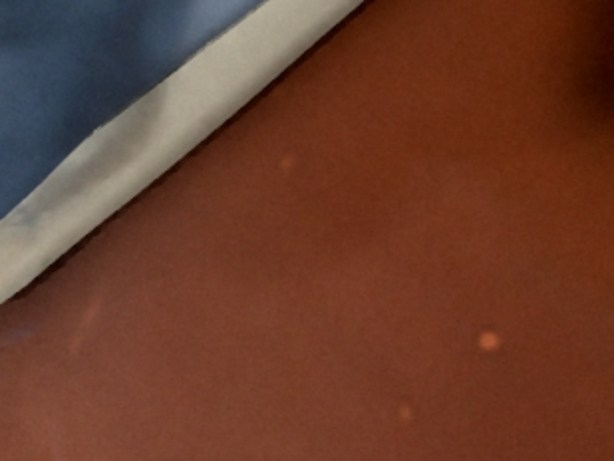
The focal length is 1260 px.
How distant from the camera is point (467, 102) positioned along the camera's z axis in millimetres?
255

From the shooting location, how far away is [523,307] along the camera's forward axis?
0.790 feet

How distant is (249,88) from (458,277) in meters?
0.06

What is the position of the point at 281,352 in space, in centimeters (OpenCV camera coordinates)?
(-0.5, 2.4, 24.7)

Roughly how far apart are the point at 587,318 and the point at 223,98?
0.271 ft

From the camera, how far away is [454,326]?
242mm

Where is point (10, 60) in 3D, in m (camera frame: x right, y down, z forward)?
(-0.046, -0.026, 0.194)

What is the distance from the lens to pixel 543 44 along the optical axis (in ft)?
0.84

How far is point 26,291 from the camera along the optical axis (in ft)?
0.86

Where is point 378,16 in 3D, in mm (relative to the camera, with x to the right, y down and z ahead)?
(15, -45, 265)

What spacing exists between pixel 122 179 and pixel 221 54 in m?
0.03

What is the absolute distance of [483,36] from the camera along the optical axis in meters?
0.26

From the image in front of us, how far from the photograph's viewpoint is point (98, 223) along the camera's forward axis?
25.7 centimetres

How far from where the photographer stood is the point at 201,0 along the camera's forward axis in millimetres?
228

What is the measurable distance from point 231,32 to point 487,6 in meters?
0.06

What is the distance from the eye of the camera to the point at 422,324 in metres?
0.24
